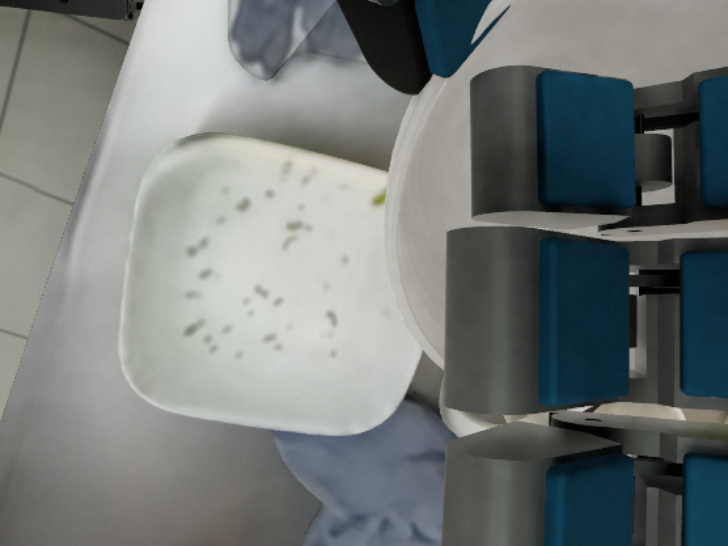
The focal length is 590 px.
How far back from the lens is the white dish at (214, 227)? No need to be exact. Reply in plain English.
About 31 cm from the camera.
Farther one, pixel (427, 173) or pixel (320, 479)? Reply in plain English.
Pixel (320, 479).
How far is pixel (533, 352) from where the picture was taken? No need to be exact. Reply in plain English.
That's 8 cm.
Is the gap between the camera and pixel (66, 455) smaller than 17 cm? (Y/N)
N
